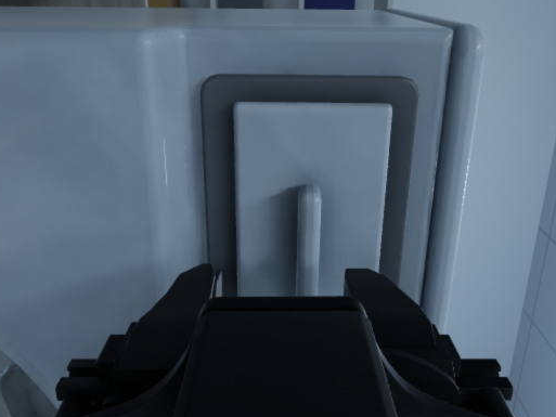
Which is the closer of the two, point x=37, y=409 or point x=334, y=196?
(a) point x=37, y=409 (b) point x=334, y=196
(b) point x=334, y=196
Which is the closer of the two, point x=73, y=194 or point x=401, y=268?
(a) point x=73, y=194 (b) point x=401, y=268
(a) point x=73, y=194
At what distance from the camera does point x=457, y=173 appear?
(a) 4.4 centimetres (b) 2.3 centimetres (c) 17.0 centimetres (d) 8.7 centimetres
(c) 17.0 centimetres
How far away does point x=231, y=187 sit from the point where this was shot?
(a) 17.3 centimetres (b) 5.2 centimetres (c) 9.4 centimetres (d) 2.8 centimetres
(a) 17.3 centimetres
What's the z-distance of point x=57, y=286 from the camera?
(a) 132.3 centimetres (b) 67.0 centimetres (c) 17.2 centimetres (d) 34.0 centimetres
(c) 17.2 centimetres
